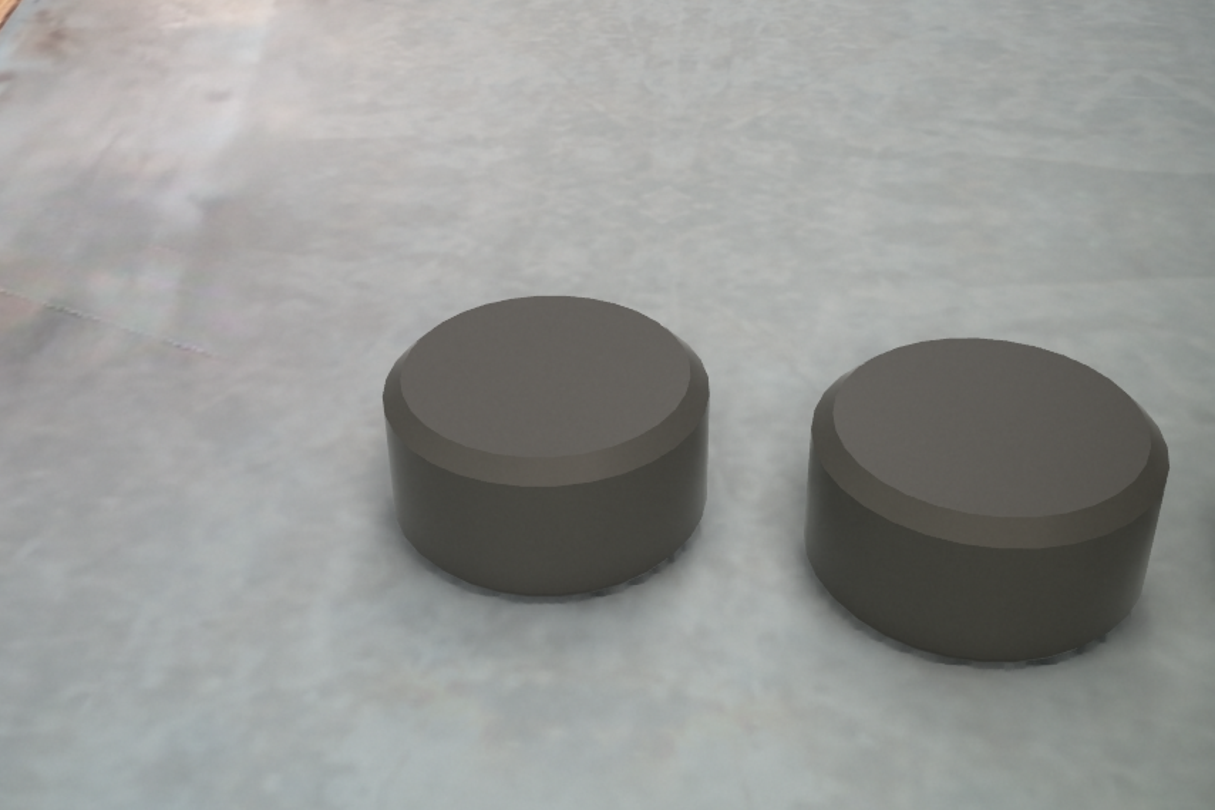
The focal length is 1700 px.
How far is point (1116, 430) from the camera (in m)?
0.326
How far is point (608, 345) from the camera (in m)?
0.358
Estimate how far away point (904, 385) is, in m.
0.341
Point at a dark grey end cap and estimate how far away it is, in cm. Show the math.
Location: (1044, 521)
Endpoints: (808, 465), (1154, 534)
Size in the image = sqrt((1154 - 808)^2 + (534 - 465)^2) = 353 px
Real size: about 6.5 cm
Distance = focal length * real size / size in the image = 1700 * 6.5 / 353 = 31.3 cm
